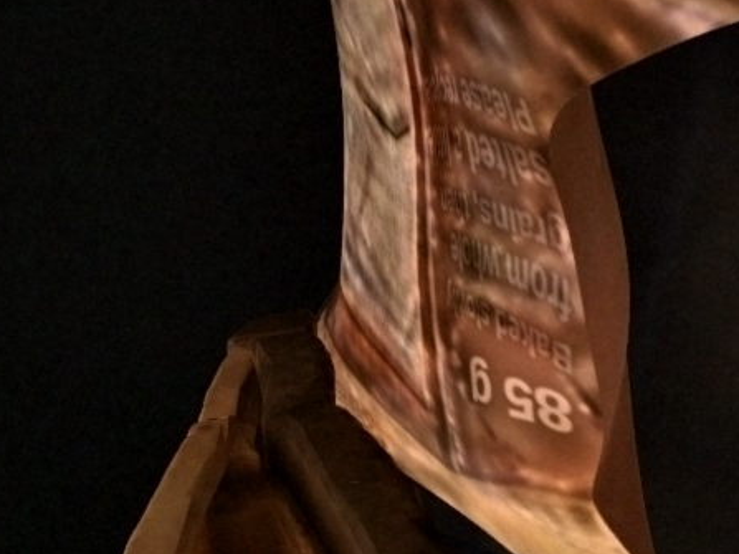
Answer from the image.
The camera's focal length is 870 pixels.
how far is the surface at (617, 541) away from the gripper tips roughly 8.5 cm
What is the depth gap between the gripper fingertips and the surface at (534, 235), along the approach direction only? That'd be 3.5 cm.
